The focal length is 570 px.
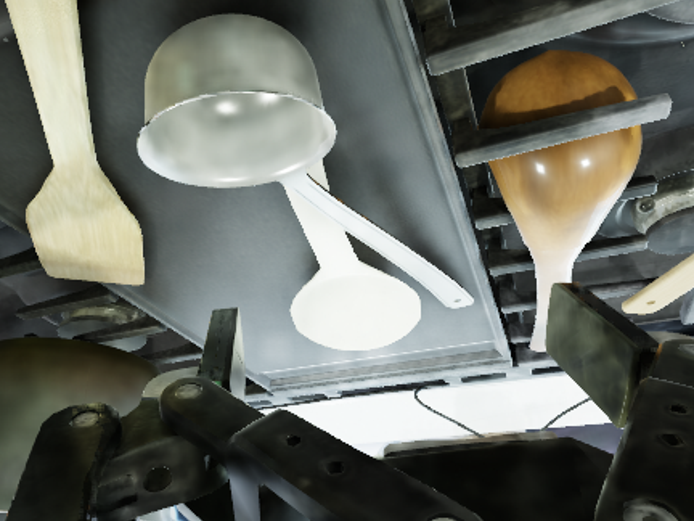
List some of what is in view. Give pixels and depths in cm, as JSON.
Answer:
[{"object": "black stovetop grate", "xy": [530, 28], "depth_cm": 20.5}, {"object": "wooden spatula", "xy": [84, 198], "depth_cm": 27.4}, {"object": "white spoon", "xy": [363, 314], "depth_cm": 38.4}, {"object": "metallic measuring cup", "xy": [224, 119], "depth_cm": 22.7}]

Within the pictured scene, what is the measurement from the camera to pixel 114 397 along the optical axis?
1.384 feet

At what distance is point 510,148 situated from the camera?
26.1 centimetres

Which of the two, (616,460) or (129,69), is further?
(129,69)

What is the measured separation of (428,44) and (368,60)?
0.074 feet

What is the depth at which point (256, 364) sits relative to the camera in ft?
1.67

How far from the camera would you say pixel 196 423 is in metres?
0.10

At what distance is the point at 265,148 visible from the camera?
0.23m

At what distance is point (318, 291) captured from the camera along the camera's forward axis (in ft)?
1.22

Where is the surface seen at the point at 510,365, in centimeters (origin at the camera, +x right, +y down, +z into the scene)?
(14.1, 9.2, 51.7)

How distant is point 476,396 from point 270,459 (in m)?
0.64

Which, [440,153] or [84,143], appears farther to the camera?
[440,153]

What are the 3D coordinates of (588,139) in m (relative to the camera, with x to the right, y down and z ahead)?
(0.106, -0.054, 0.264)

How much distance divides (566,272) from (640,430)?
0.25 meters

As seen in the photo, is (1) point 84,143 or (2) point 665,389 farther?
(1) point 84,143

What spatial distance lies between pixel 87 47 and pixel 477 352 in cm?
39.9

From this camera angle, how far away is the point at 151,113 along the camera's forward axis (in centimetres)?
17.6

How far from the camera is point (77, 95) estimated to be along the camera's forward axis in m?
0.21
